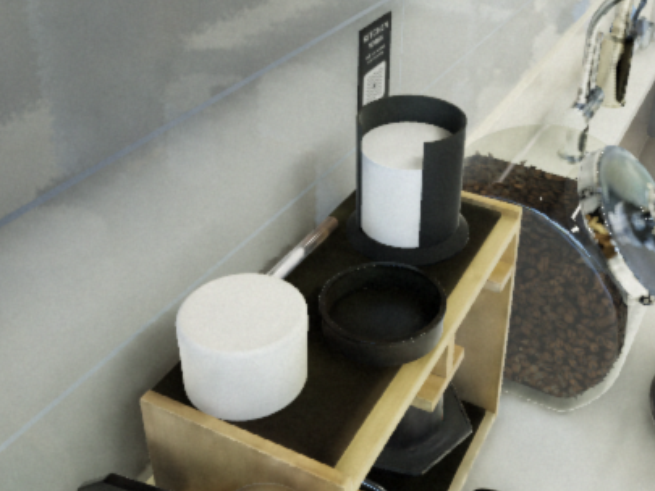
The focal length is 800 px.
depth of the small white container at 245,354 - 371 millimeters.
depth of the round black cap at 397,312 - 454 millimeters.
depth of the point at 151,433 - 412 millimeters.
